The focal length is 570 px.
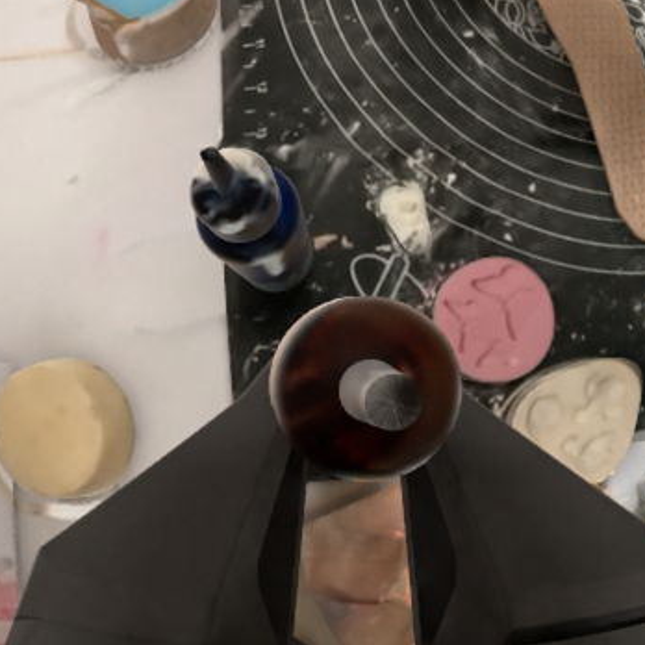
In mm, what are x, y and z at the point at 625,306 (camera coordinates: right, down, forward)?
(140, -3, 238)

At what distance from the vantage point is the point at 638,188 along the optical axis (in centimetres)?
23.8

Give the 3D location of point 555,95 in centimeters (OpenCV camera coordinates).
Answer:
(11.5, -10.9, 24.7)

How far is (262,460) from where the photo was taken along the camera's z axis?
6.7cm

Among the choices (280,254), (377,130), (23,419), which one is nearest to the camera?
(280,254)

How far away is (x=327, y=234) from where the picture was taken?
24.5 centimetres

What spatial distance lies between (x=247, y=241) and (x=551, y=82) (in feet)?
0.624

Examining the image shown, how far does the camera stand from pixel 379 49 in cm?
25.1

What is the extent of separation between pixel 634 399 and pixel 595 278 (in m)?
0.058

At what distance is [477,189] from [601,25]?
123 mm

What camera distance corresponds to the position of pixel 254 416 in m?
0.078

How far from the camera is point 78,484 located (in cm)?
21.2

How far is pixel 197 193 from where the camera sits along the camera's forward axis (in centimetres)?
13.4

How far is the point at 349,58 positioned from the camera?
25.1 centimetres

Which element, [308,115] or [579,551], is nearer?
[579,551]

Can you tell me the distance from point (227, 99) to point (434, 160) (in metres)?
0.102

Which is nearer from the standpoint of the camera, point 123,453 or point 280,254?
point 280,254
